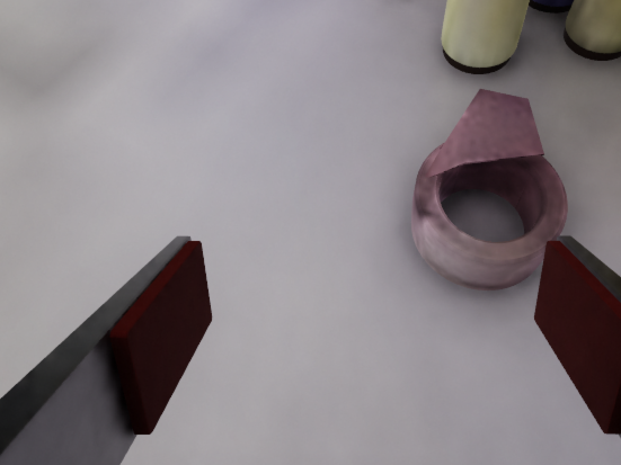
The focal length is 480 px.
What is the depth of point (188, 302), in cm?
11.0
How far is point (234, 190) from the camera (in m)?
0.24
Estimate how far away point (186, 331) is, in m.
0.11
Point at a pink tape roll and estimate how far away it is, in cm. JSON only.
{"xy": [509, 143], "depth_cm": 20.1}
